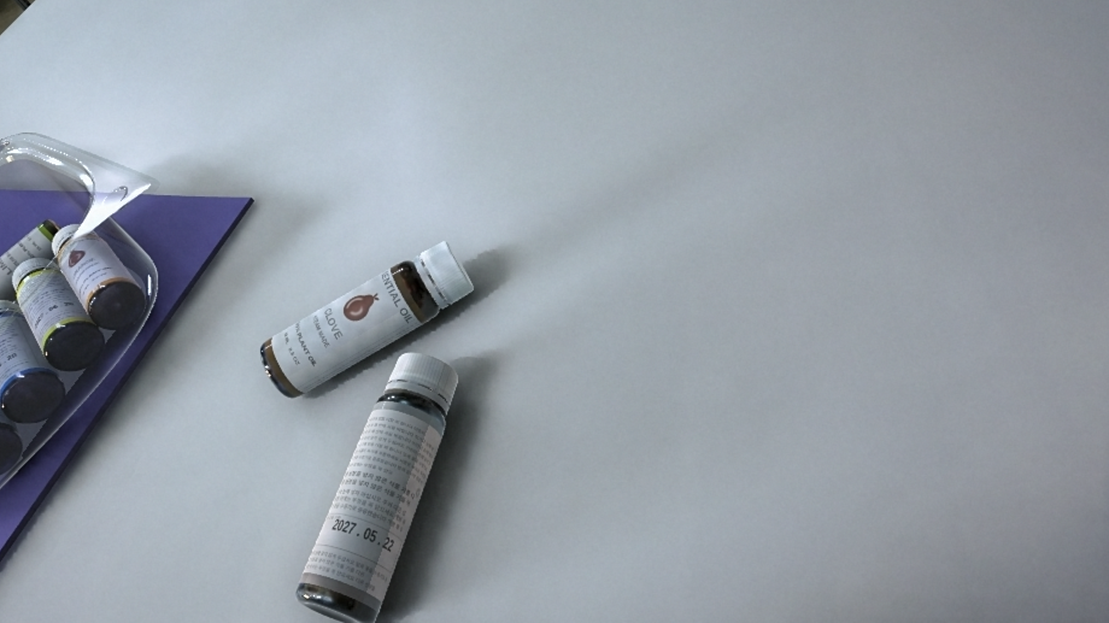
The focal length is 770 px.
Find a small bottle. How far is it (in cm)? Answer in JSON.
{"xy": [338, 593], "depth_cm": 20.5}
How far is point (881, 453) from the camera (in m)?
0.20
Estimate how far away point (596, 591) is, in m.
0.20
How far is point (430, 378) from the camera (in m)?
0.24
